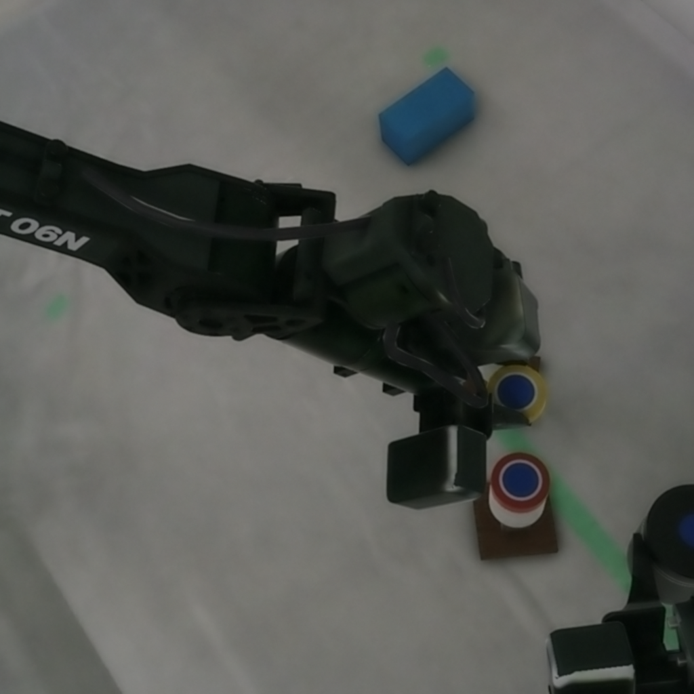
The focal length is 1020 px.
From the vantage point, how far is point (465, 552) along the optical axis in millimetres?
791

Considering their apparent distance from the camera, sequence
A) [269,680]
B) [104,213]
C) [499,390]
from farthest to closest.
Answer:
1. [269,680]
2. [499,390]
3. [104,213]

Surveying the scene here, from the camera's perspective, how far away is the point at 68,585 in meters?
0.814

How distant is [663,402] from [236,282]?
0.458 metres

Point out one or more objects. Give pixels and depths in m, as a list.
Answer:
- blue block (415, 126): 0.909 m

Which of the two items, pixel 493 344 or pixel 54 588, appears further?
pixel 54 588

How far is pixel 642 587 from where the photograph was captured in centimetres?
52.3

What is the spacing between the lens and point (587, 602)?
766 millimetres

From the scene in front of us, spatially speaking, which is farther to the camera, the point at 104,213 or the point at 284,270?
the point at 284,270

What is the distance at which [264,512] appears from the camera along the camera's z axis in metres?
0.821

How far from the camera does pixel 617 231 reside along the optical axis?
0.890 meters

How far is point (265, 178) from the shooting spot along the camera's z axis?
0.952 m

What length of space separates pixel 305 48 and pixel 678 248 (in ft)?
1.348

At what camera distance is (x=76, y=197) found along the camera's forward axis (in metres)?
0.476

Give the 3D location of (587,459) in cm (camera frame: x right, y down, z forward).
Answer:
(19.2, 9.0, 81.0)

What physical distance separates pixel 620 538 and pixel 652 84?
1.419 feet

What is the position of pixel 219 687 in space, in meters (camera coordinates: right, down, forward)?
(-0.097, 0.258, 0.770)

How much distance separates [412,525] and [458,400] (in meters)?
0.233
